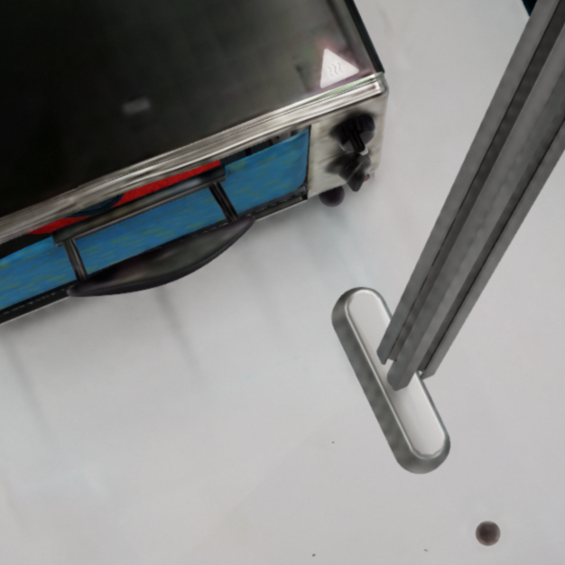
<question>From the camera, how far is the toaster oven at <50, 93>? Report lengths in feet. Leave out the unit.</question>
<answer>7.6</answer>
<question>Can you tell how far the surface at <187, 298> is from the camera? Report lengths in feet. Leave out the unit.</question>
<answer>8.2</answer>
<question>Measure how far the surface at <296, 329> and the toaster oven at <50, 93> are from each other. Report lengths in feet. Leave out the unit.</question>
<answer>1.0</answer>
<question>What's the distance from my viewpoint to the surface at <21, 305>? Report lengths in feet. Leave out the unit.</question>
<answer>7.9</answer>
